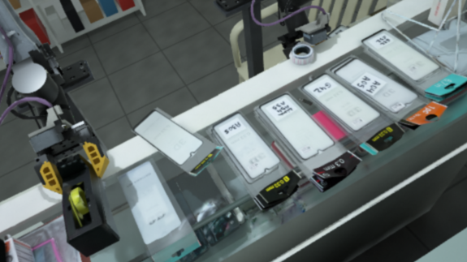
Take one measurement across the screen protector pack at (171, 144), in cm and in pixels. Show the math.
Real size ≈ 7.7 cm
Opposite edges: (164, 155), (184, 127)
Apparent size = √((184 − 164)² + (155 − 127)²) = 34 px
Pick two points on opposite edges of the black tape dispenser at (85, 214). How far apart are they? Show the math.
Real size ≈ 15.9 cm
Opposite edges: (67, 157), (97, 252)
Apparent size = √((97 − 67)² + (252 − 157)²) = 100 px
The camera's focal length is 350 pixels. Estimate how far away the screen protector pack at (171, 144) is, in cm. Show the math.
Depth = focal length × real size / apparent size = 350 × 7.7 / 34 = 79.3 cm
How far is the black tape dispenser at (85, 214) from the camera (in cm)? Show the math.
Depth = focal length × real size / apparent size = 350 × 15.9 / 100 = 55.6 cm
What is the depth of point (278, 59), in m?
1.793
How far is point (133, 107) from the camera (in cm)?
236.6
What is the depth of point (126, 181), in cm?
72.6
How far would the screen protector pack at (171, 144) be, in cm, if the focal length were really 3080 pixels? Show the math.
Depth = focal length × real size / apparent size = 3080 × 7.7 / 34 = 697.5 cm
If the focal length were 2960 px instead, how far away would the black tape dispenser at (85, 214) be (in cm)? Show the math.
Depth = focal length × real size / apparent size = 2960 × 15.9 / 100 = 470.6 cm
